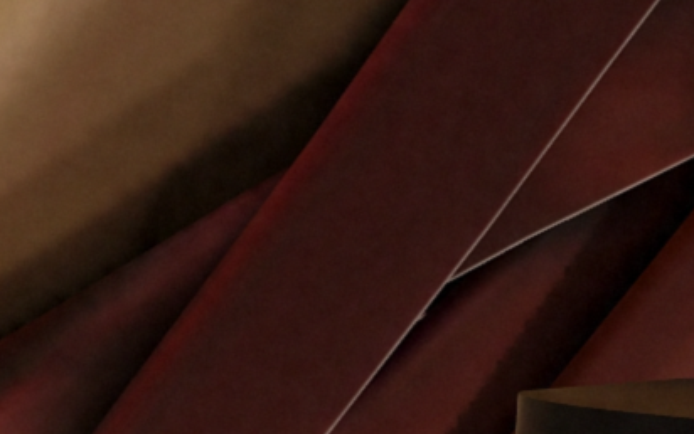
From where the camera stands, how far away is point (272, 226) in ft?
0.394

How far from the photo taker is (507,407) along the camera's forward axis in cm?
14.6

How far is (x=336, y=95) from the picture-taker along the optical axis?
132mm

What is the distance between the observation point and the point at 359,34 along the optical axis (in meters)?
0.130

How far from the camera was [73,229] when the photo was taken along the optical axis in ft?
0.424

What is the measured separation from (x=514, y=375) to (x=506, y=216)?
0.020m

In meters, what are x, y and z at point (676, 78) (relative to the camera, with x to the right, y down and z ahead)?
(0.024, -0.010, 0.127)

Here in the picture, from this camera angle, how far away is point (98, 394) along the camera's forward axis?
0.417 feet

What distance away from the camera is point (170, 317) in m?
0.125

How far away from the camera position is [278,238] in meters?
0.120

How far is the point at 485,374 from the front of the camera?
0.468ft

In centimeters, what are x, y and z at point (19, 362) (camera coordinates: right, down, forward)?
(-2.3, 1.0, 12.3)

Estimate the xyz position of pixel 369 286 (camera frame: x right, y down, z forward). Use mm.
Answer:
(2, 5, 125)
